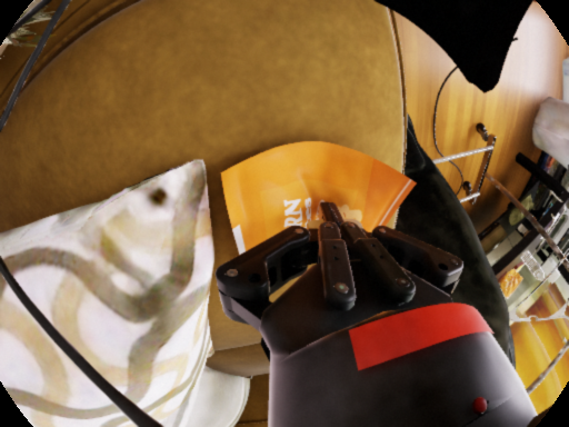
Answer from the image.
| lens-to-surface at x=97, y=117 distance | 11.0 cm |
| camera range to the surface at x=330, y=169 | 15.4 cm |
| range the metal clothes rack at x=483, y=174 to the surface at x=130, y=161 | 118.3 cm |
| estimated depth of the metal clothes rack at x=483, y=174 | 73.5 cm |
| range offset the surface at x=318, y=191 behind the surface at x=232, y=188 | 3.0 cm |
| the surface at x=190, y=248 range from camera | 15.0 cm |
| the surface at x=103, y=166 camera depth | 13.1 cm |
